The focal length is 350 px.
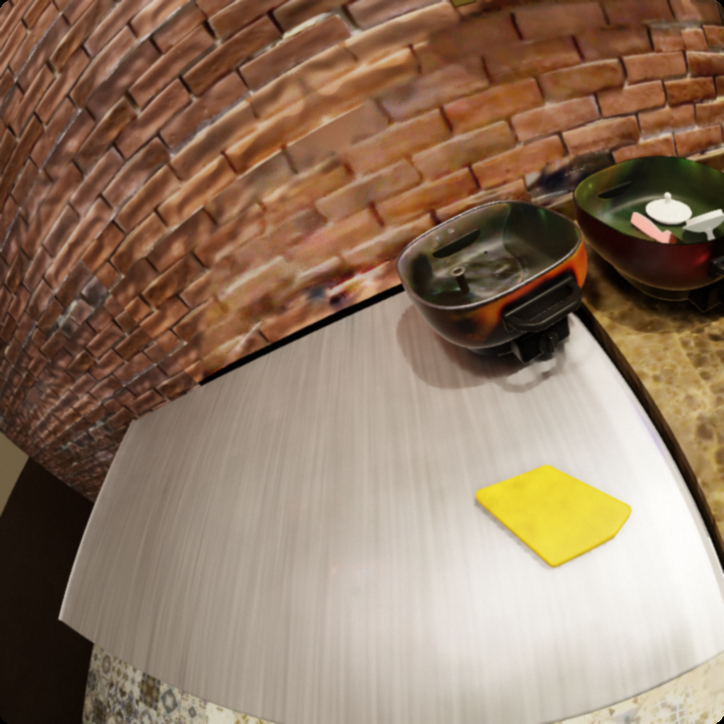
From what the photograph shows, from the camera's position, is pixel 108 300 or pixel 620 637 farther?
pixel 108 300

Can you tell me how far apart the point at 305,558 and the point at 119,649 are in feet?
1.849

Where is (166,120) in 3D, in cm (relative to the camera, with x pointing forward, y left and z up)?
(53.9, 41.9, 51.8)

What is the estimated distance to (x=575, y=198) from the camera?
484 mm

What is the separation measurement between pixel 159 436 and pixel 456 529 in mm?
986

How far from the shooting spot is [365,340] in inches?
30.50

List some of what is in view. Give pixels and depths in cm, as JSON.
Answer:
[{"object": "pink handled knife", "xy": [646, 224], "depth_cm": 43.0}, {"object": "cooker pot", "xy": [491, 322], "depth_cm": 44.7}, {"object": "yellow slab", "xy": [559, 506], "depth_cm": 32.8}]

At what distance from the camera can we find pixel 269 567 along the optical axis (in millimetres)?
476

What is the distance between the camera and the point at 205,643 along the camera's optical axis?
407 millimetres

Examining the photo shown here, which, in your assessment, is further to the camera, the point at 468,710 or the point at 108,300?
the point at 108,300

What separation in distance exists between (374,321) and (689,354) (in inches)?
25.31

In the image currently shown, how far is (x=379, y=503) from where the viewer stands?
474 mm

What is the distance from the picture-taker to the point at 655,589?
0.213m

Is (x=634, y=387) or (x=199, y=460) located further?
(x=199, y=460)

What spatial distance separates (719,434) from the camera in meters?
0.251

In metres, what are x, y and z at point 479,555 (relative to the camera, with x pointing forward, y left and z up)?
(0.353, -0.139, -0.229)

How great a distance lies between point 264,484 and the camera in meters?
0.616

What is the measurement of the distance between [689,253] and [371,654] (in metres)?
0.636
